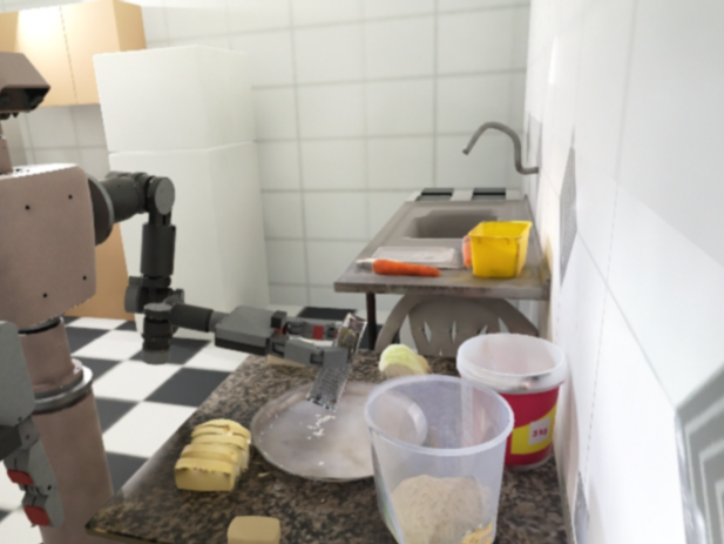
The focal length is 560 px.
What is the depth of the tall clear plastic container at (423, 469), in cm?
75.8
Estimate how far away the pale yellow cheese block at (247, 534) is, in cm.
81.4
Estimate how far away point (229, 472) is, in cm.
94.7
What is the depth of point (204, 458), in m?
0.97
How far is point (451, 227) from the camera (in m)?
2.17
